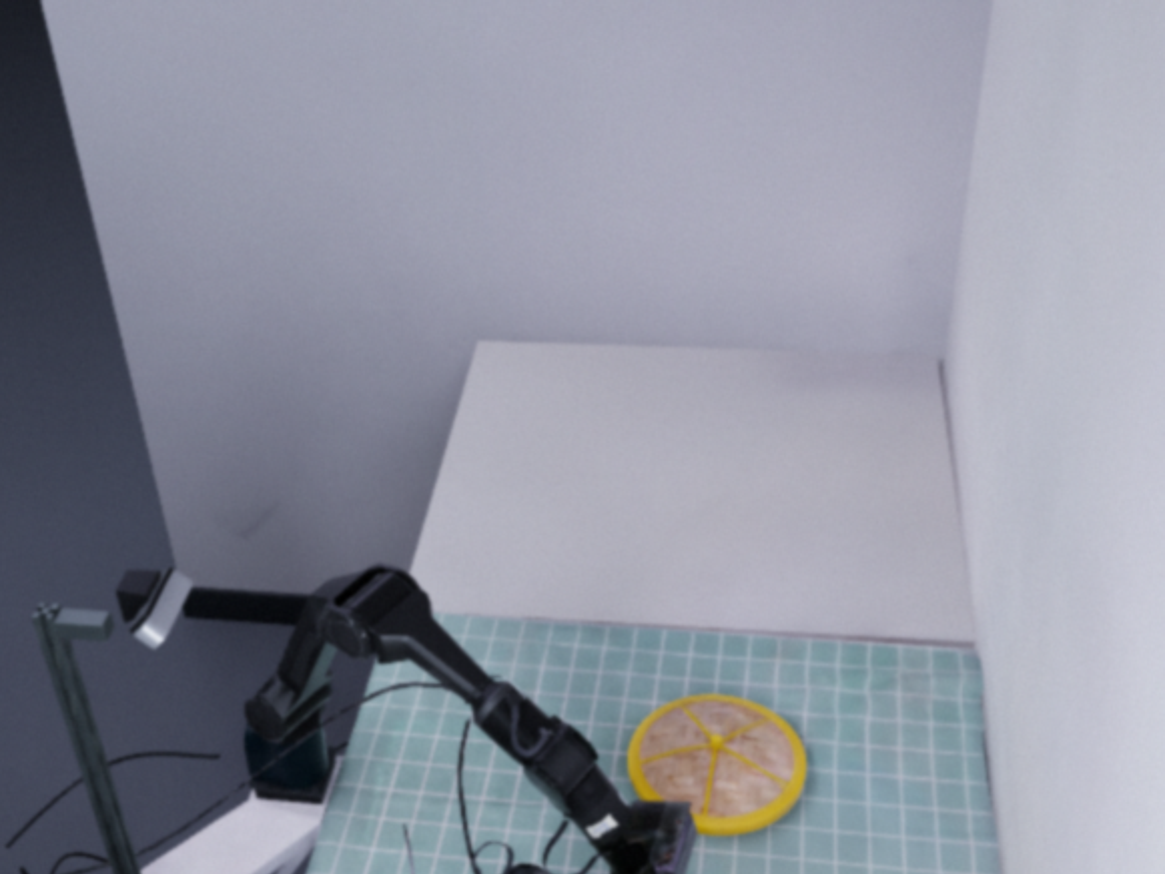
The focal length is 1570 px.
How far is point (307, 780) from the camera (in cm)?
193.8
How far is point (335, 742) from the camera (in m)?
3.052
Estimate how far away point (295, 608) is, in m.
3.297
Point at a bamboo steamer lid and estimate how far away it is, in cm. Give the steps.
Location: (722, 740)
Edges: (645, 719), (792, 805)
Span in pixels = √((792 − 645)² + (805 − 719)²) = 170 px
True span ≈ 21.8 cm
Depth = focal length × true span / span in pixels = 1570 × 21.8 / 170 = 201.3 cm
